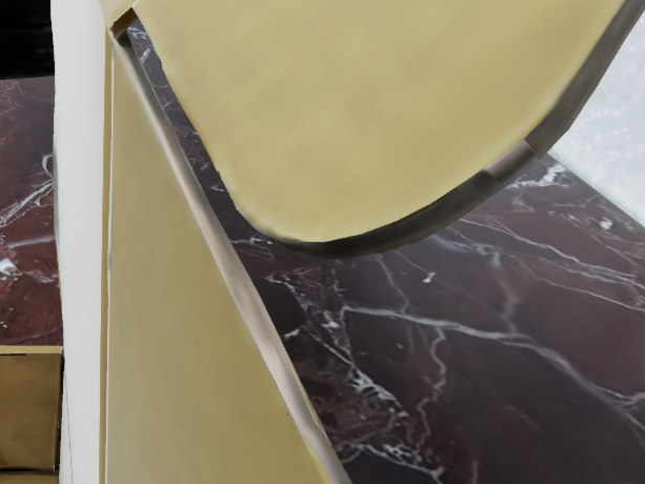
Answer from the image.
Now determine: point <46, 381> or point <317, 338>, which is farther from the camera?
Looks like point <317, 338>.
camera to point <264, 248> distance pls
About 44.5 centimeters from the camera.
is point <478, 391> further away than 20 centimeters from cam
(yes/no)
yes
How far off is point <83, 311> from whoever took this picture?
12.1 centimeters.
